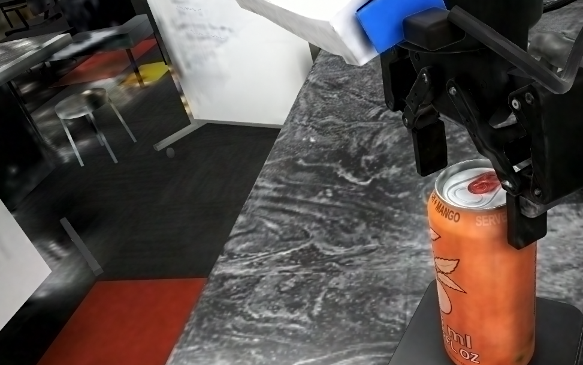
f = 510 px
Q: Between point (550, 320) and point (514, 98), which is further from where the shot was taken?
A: Point (550, 320)
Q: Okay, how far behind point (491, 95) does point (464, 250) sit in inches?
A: About 2.3 in
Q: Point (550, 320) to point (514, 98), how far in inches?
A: About 9.7 in
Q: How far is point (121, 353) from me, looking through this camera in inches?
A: About 79.8 in
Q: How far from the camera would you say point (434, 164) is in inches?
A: About 13.9 in
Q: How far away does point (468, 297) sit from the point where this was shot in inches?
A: About 12.7 in
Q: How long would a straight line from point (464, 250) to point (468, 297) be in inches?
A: About 1.6 in
